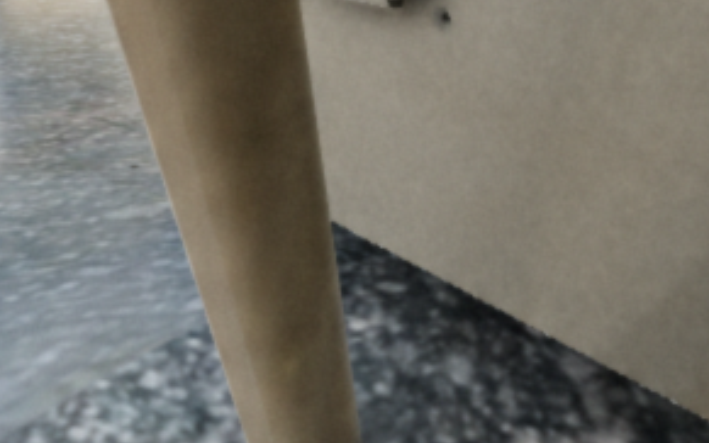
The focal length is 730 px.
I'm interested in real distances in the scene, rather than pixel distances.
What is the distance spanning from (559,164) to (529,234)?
32mm

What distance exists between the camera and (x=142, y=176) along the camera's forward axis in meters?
0.534

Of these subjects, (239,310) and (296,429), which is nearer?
(239,310)

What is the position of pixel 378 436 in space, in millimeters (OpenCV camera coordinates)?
(10, 90, 309)

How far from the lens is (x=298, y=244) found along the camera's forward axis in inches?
8.05

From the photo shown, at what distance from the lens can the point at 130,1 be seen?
0.507ft

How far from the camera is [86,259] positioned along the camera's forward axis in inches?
16.84

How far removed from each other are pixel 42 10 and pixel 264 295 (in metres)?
0.977

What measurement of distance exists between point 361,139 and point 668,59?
5.70 inches

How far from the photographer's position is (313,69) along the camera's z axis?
0.343m

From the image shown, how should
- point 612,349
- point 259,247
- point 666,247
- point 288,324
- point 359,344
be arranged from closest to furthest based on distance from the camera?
point 259,247 → point 288,324 → point 666,247 → point 612,349 → point 359,344

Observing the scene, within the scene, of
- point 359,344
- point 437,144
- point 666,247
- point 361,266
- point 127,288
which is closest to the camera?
point 666,247

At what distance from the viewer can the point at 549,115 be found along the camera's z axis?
0.845ft

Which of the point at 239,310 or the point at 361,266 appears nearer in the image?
the point at 239,310

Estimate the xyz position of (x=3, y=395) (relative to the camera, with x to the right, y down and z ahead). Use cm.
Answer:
(-15.5, 7.7, 32.3)

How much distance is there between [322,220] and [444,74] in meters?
0.106

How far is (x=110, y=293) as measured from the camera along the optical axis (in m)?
0.397

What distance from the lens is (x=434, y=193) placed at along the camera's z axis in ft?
1.017

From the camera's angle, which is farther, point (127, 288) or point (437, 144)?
point (127, 288)

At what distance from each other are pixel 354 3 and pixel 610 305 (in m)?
0.160

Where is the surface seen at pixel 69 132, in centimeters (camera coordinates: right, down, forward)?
(-23.9, -7.4, 60.8)

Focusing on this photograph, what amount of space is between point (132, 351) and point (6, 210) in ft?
0.623

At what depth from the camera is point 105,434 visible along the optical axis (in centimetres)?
30.4
